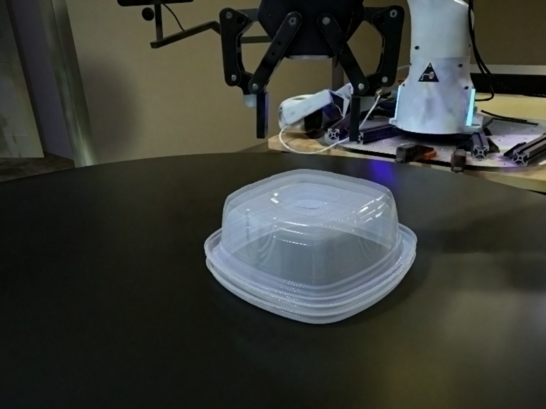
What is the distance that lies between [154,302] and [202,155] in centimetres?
48.0

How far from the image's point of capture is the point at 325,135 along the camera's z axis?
3.262ft

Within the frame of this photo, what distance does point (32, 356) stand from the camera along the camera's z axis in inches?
12.71

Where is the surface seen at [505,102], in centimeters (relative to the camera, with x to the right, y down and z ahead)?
(70.0, -30.7, 132.0)

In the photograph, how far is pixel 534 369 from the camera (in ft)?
0.944

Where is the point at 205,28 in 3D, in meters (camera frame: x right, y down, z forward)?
(-0.175, -0.458, 1.143)

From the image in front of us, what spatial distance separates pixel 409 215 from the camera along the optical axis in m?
0.527

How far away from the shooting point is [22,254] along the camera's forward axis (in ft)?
1.571

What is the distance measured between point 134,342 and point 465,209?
1.341ft

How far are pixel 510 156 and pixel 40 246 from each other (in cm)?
75.4

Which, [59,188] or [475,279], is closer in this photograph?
[475,279]

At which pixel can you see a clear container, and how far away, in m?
(268, 228), 0.354 m

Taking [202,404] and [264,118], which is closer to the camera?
[202,404]

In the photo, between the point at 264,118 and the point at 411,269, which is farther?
the point at 411,269

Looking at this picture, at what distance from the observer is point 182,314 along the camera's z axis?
0.363 m

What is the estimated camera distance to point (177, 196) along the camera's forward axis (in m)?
0.627

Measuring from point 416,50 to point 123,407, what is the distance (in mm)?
793

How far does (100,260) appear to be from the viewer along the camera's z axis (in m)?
0.457
